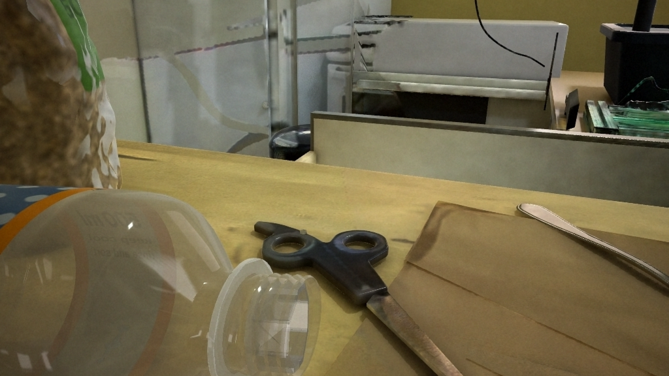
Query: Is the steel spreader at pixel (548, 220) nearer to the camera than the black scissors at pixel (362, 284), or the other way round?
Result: the black scissors
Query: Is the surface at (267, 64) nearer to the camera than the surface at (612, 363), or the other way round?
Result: the surface at (612, 363)
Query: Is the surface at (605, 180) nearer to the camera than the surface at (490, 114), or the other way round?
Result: the surface at (605, 180)
